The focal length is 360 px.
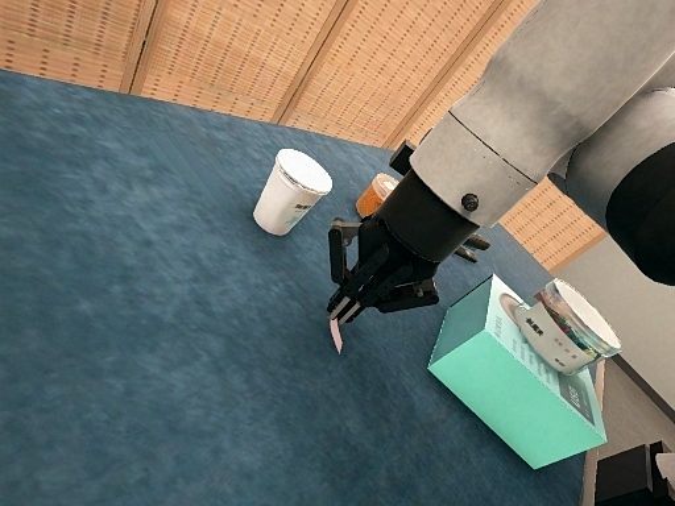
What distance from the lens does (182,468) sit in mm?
230

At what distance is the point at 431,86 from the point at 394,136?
9.64 inches

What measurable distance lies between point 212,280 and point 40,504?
0.637 ft

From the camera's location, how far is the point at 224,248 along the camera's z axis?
0.383 meters

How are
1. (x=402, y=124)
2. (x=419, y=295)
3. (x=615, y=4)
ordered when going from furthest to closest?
1. (x=402, y=124)
2. (x=419, y=295)
3. (x=615, y=4)

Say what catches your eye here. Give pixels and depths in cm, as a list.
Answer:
- white paper cup (286, 194): 40.6 cm
- clear round jar (563, 344): 40.8 cm
- teal box (471, 360): 41.7 cm

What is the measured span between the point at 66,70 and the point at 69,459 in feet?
3.193

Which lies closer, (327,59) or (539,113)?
(539,113)

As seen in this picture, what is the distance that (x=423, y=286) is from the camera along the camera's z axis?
34.2 cm

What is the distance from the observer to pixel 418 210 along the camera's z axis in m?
0.275

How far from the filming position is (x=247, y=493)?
0.241 m

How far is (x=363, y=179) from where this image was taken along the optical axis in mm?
746

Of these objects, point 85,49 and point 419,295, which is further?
point 85,49

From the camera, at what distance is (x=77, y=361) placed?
9.28 inches

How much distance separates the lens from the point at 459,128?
0.246 metres

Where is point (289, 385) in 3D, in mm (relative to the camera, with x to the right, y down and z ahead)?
(-43, 117, 316)

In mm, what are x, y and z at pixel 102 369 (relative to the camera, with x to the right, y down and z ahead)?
(-159, 79, 241)

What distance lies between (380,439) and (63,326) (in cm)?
27.4
